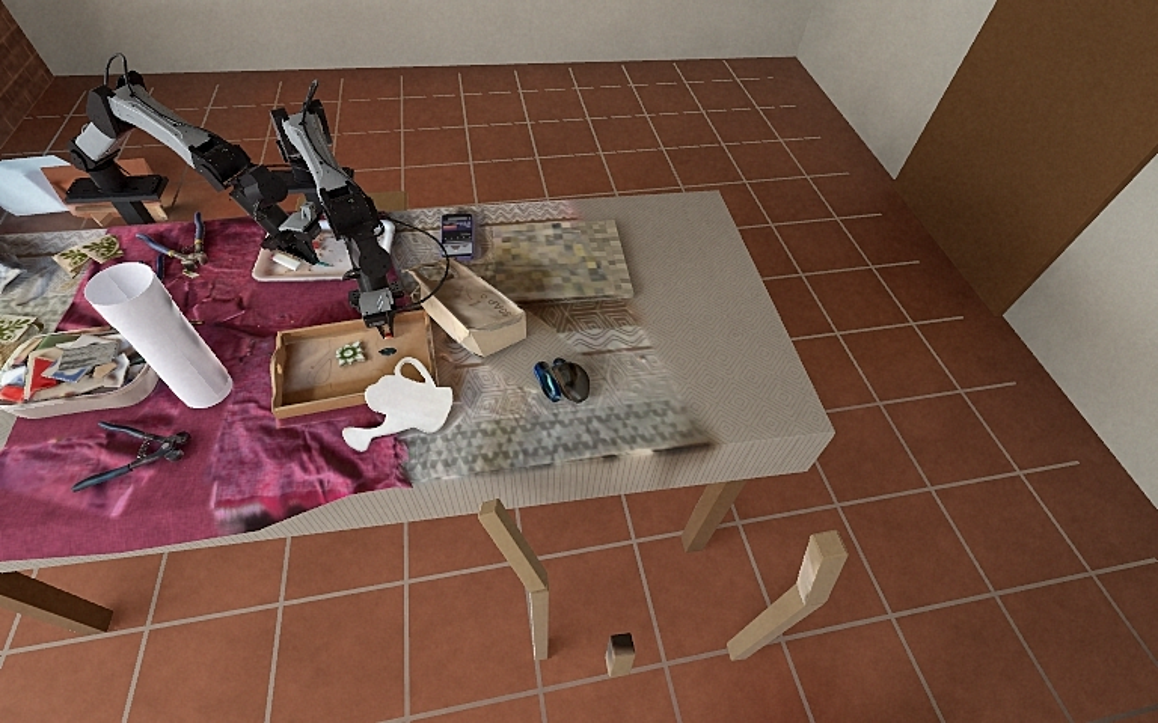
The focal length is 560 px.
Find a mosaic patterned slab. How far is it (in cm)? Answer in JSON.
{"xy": [523, 262], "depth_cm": 129.1}
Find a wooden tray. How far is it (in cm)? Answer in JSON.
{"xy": [311, 360], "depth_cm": 110.8}
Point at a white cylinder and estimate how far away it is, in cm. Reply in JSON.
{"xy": [192, 366], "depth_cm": 96.6}
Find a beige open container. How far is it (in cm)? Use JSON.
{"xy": [481, 311], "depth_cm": 111.6}
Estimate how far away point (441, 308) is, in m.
1.110
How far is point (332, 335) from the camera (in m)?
1.149
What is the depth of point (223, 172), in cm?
109.0
